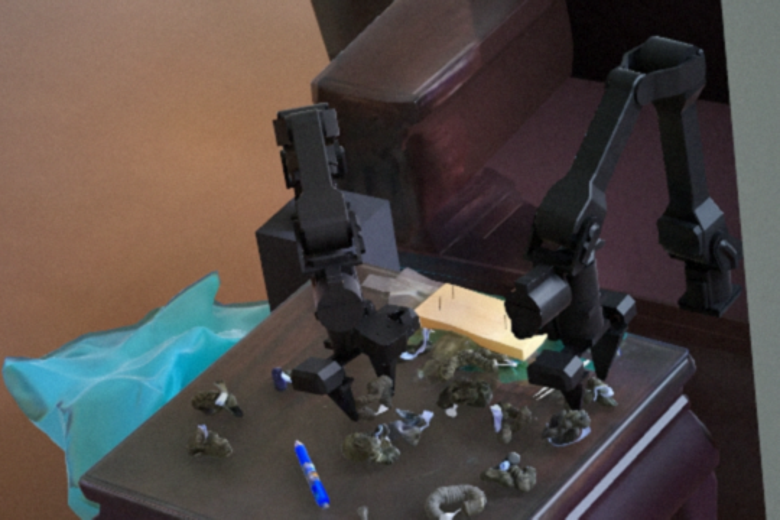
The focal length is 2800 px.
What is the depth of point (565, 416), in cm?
343.0
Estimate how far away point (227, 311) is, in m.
4.646
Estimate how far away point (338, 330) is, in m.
3.402
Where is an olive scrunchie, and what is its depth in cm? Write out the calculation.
Position in the image: (460, 358)
Edges: (438, 369), (506, 356)
Span in pixels = sqrt((506 - 438)^2 + (369 - 356)^2) = 69 px
True span ≈ 9.1 cm
Depth = focal length * true span / span in pixels = 2800 * 9.1 / 69 = 369.3 cm
